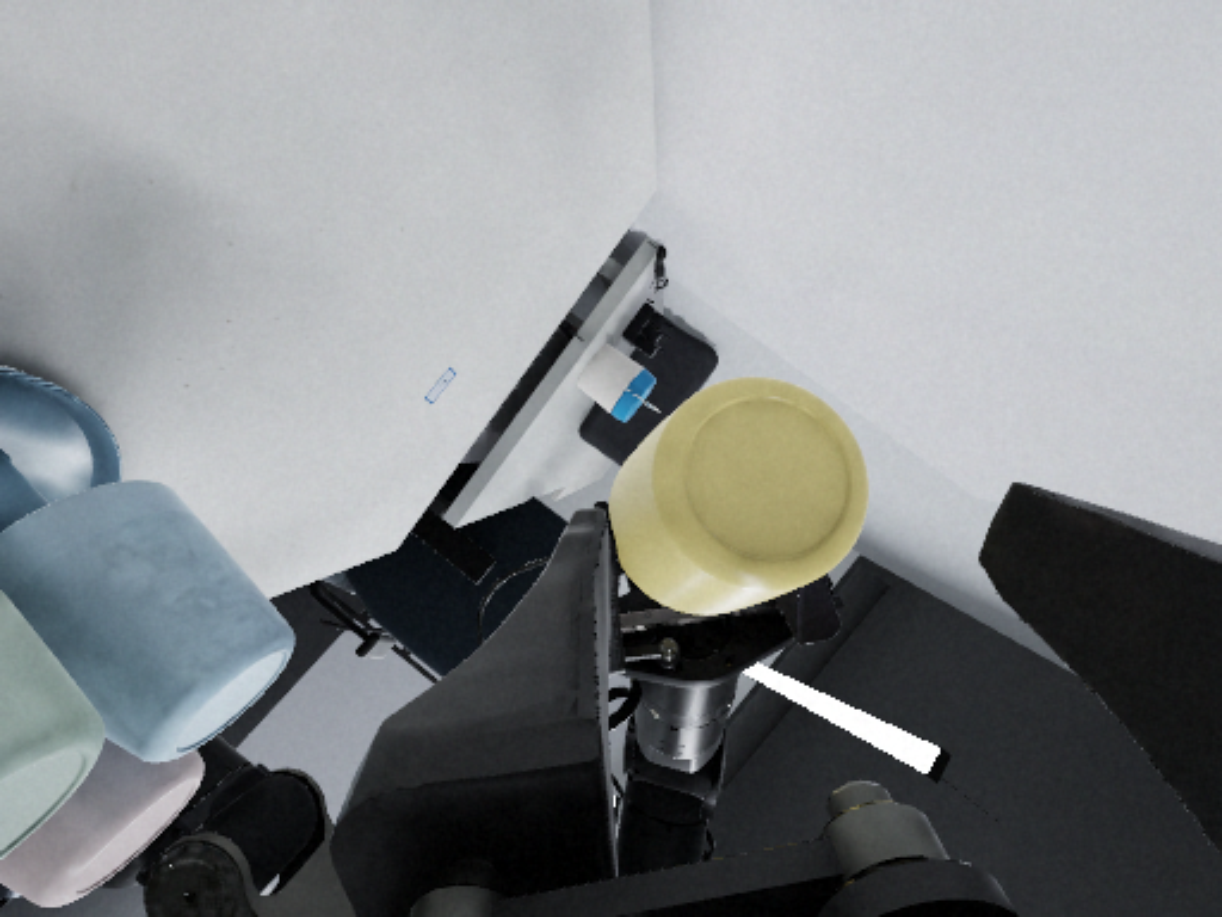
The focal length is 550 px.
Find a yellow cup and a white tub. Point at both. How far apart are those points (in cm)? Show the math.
Yellow cup: pixel (774, 521), depth: about 13.5 cm
White tub: pixel (619, 385), depth: about 96.9 cm
Offset across the image: about 14.7 cm
Depth offset = 96.9 - 13.5 = 83.4 cm
Straight-line distance = sqrt(offset across the image^2 + depth offset^2) = sqrt(14.7^2 + 83.4^2) = 84.7 cm
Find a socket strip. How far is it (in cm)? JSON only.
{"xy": [645, 345], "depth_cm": 106.9}
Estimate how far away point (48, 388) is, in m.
0.20
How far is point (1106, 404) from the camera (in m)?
0.47
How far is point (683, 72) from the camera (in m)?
0.45
